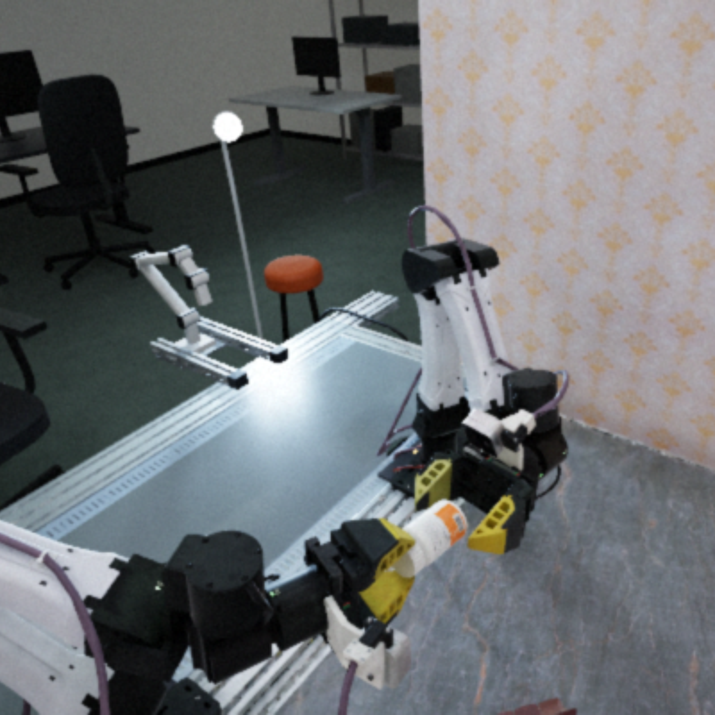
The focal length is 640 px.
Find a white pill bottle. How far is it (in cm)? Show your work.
Pixel: (453, 524)
Edge pixels: (423, 511), (449, 546)
Apparent size = √((449 - 423)² + (546 - 511)²) = 44 px
Real size ≈ 4.3 cm
Depth = focal length × real size / apparent size = 640 × 4.3 / 44 = 62.5 cm
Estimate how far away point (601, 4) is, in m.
0.94
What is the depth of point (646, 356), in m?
1.15
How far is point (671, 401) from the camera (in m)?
1.16
